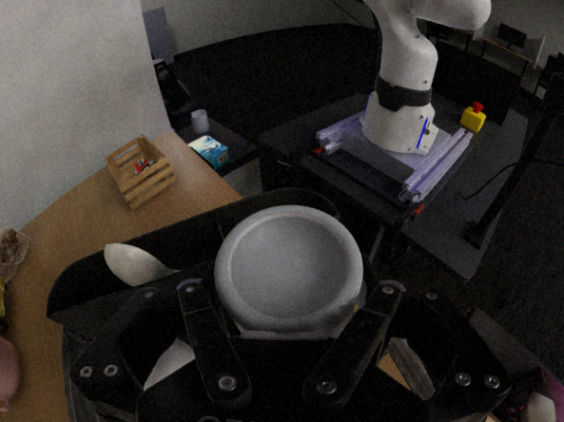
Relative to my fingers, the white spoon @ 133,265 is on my left.
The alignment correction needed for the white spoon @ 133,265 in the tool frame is 4.9 in to the left and 0.5 in down.
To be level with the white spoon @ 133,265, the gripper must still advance 0.4 in.
